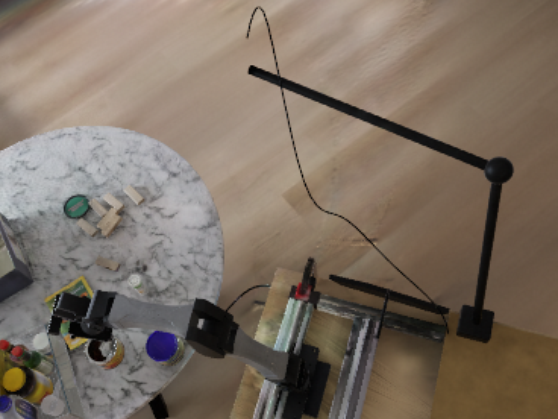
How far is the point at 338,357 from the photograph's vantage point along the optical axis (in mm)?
1576

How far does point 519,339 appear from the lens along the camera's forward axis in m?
1.557

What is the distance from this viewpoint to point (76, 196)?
1.859m

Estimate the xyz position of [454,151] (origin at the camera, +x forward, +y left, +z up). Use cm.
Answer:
(123.7, -35.7, 11.9)

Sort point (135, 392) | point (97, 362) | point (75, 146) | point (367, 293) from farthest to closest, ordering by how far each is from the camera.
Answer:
point (75, 146)
point (367, 293)
point (135, 392)
point (97, 362)

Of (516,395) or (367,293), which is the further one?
(367,293)

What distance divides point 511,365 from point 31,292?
135.2 cm

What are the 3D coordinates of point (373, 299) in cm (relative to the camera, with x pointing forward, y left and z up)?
(164.3, -25.9, -25.0)

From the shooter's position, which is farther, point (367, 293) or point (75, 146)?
point (75, 146)

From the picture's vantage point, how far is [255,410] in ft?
4.901

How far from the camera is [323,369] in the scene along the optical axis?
5.056ft

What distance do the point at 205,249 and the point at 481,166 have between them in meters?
0.834

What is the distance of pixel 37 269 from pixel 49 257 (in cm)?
5.1

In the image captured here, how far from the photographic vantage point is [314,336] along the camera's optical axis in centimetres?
160.9

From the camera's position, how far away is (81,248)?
1.773 metres

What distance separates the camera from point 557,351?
5.035ft

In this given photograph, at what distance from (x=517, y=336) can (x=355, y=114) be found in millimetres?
744
